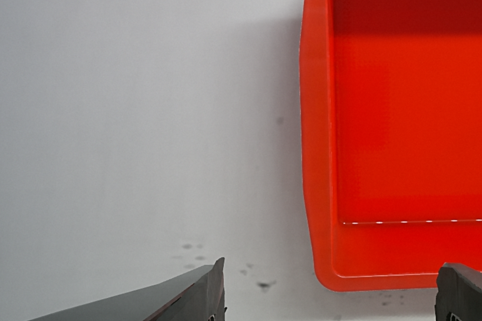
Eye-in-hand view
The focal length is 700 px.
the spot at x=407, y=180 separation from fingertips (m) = 0.167
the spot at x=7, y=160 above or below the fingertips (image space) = above
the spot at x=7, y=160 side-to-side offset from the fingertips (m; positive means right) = -0.150
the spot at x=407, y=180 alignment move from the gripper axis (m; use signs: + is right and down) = 0.038, 0.038
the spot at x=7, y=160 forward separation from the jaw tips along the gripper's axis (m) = 0.164
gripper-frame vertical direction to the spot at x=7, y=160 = down
